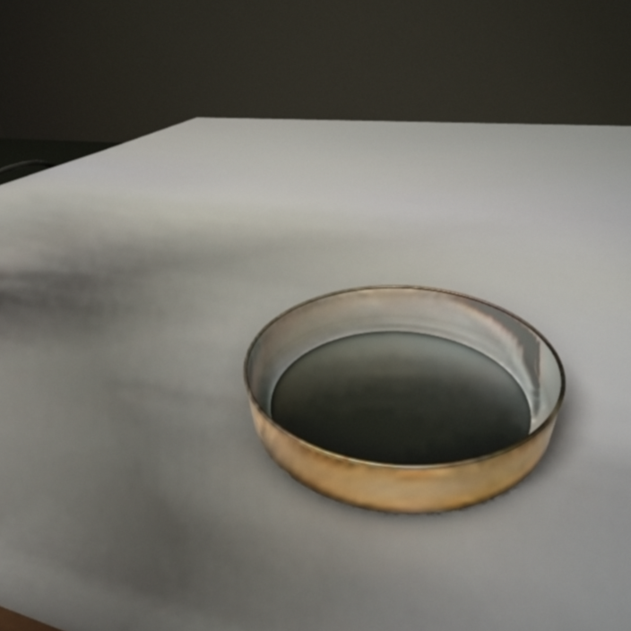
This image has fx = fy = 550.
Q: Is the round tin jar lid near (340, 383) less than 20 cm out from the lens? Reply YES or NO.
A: YES
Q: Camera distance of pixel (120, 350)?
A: About 16.6 cm.
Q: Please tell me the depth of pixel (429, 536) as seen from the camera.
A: That's 10.3 cm.
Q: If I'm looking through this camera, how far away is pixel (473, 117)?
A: It's about 168.5 cm away.
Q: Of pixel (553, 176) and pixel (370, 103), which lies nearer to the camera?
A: Pixel (553, 176) sits closer.
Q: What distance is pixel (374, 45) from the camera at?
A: Maybe 168.7 cm.
